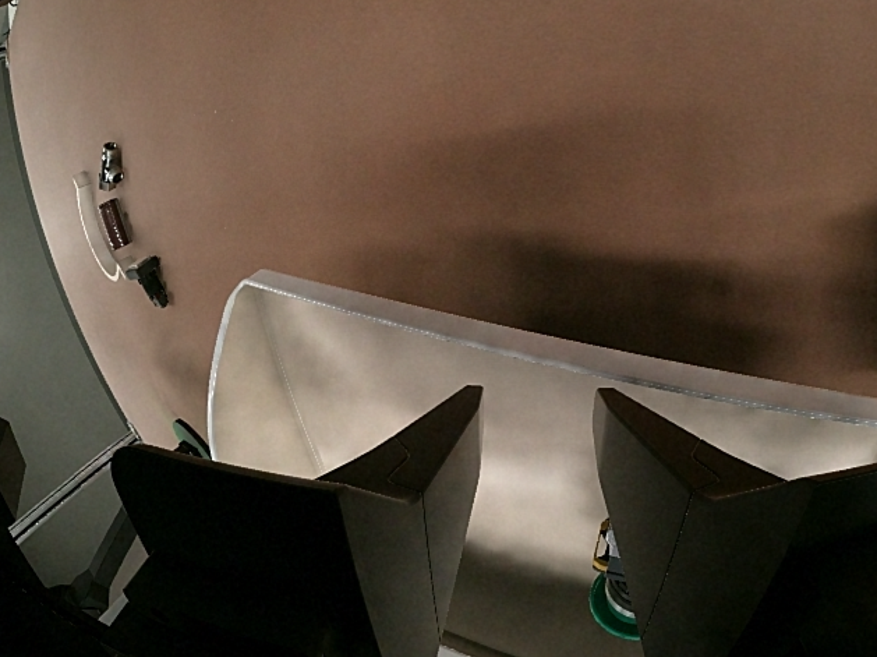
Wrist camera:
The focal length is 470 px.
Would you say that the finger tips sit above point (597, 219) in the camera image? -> No
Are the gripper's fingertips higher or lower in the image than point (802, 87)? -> Lower
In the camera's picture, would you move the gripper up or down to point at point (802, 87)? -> Up
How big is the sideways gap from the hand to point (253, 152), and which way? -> Left 19.3 centimetres
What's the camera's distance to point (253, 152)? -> 29.4 centimetres
